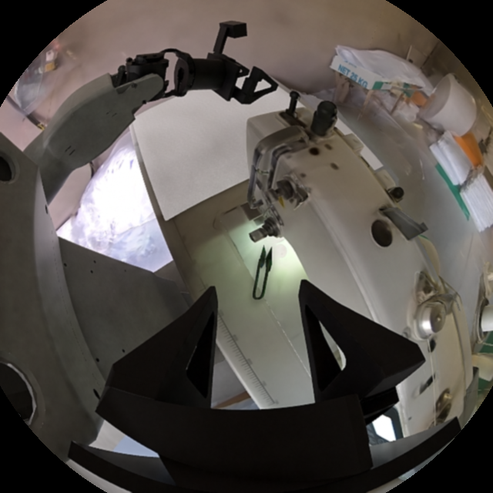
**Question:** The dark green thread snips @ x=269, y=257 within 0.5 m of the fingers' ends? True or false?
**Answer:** True

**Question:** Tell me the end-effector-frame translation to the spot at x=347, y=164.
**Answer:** Right 0.080 m, up 0.069 m, forward 0.073 m

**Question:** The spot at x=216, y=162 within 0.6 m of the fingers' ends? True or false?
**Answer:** True

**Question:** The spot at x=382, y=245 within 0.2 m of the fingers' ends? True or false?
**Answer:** True

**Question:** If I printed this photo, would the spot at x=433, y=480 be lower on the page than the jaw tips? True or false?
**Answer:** True

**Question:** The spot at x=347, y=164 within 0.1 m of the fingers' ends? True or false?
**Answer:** False

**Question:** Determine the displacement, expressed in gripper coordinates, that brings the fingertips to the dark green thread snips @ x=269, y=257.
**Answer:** Right 0.036 m, down 0.111 m, forward 0.198 m

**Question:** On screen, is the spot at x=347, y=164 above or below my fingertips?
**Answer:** Above

